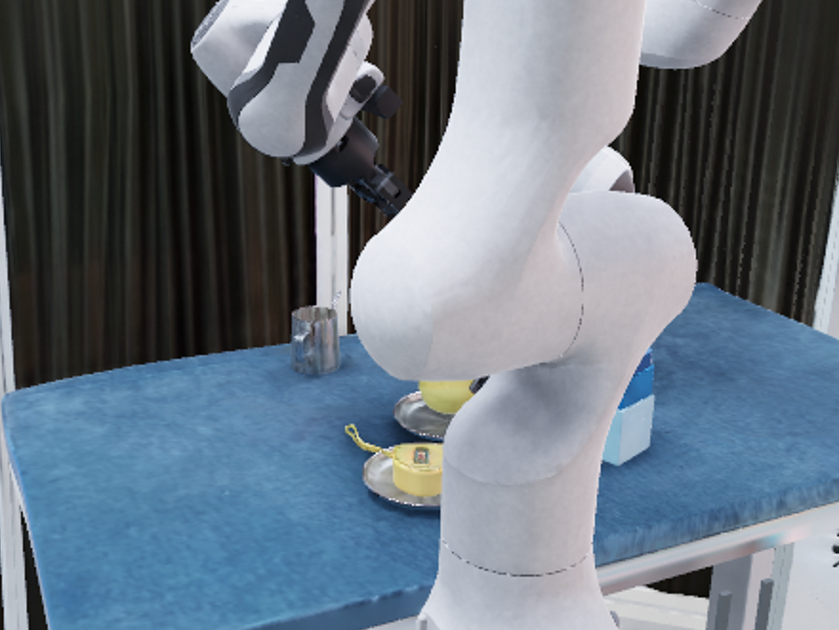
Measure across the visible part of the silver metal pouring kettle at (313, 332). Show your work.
Actual size ≈ 6.3 cm
Edge pixels: (292, 332), (338, 332)
Size in pixels = 338 − 292 = 46 px
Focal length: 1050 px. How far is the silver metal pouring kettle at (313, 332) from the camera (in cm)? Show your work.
Depth = focal length × actual size / size in pixels = 1050 × 6.3 / 46 = 143.8 cm
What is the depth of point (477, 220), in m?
0.628
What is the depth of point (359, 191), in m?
1.163
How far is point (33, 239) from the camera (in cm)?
140.3
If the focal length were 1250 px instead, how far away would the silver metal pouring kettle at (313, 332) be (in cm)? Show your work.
Depth = focal length × actual size / size in pixels = 1250 × 6.3 / 46 = 171.2 cm
